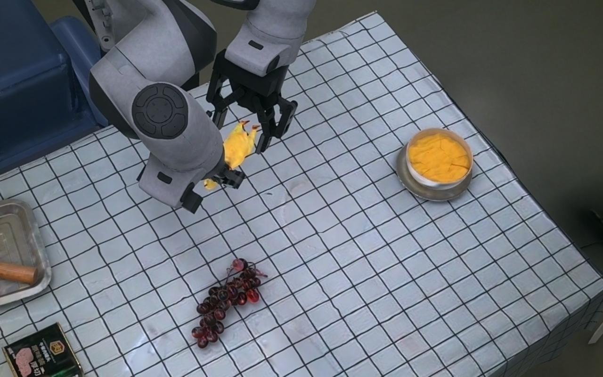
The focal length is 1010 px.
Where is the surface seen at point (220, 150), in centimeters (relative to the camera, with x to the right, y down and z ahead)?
(-11.0, -5.2, 137.6)

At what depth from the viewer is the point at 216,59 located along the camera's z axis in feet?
4.698

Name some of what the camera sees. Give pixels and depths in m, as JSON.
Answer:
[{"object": "wooden rolling pin", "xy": [19, 271], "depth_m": 1.564}, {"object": "yellow rubber chicken", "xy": [238, 140], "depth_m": 1.575}, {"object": "bowl", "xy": [424, 181], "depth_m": 1.706}]

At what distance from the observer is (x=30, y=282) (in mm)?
1570

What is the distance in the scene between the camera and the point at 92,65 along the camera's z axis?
2.260m

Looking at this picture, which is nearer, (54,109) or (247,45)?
(247,45)

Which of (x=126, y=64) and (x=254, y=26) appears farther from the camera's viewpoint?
(x=254, y=26)

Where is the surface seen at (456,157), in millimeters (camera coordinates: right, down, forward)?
(269, -53, 1749)

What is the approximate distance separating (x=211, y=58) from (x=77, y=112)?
0.695 m

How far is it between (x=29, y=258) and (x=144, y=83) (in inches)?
19.56

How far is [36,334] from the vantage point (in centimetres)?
148.9

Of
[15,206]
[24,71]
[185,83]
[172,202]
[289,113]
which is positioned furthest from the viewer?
[185,83]

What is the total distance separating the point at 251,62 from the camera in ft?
4.591

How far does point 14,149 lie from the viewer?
189.4 centimetres

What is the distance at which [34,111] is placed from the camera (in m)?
1.852

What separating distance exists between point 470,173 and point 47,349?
0.773 m

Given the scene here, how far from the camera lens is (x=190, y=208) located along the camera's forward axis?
4.521 ft

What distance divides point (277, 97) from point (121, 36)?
1.451 ft
